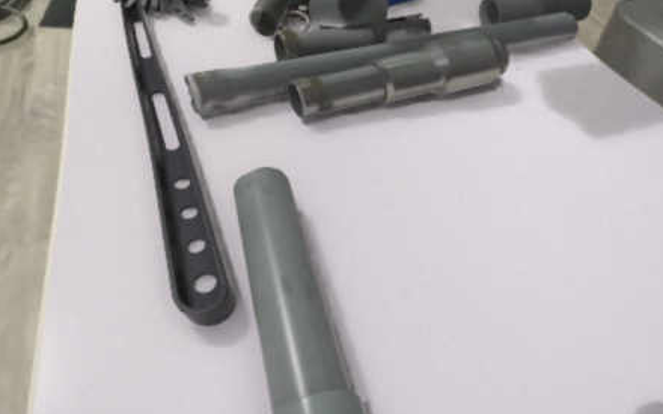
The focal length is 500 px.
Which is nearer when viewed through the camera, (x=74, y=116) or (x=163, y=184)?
(x=163, y=184)

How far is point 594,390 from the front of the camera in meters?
0.196

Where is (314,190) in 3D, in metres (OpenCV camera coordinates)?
(-0.009, -0.009, 0.260)

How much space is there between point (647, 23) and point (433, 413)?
0.452m

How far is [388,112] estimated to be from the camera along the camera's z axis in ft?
1.027

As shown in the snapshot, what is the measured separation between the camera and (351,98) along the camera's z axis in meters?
0.297

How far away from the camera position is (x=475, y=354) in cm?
20.2

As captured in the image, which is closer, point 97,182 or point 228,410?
point 228,410

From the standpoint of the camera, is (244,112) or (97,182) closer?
(97,182)

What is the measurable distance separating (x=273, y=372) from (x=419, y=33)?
27.2 cm

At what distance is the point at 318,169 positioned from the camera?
0.891ft

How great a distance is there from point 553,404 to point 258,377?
11.2cm

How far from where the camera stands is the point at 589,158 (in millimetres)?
296

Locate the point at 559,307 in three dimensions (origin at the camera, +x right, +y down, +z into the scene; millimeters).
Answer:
(100, 44, 221)

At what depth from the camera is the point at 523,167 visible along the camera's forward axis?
0.936ft

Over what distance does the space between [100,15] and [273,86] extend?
0.172 m

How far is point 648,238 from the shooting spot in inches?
10.02
